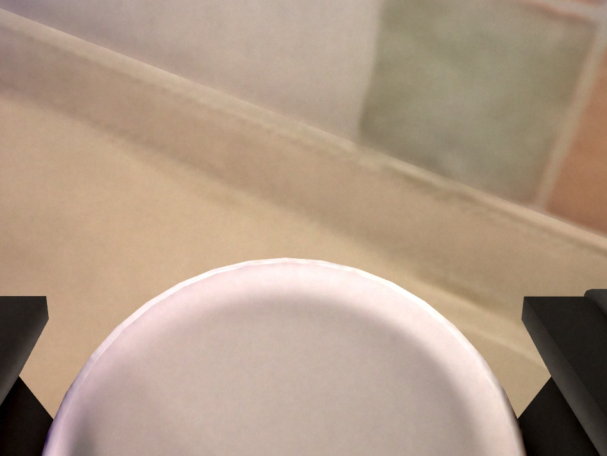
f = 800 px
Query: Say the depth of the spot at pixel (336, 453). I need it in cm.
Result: 8.7 cm
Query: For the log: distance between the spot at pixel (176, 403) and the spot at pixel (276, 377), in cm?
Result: 1.2 cm
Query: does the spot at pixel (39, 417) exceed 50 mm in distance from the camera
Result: Yes
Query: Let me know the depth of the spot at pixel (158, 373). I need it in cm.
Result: 9.3 cm
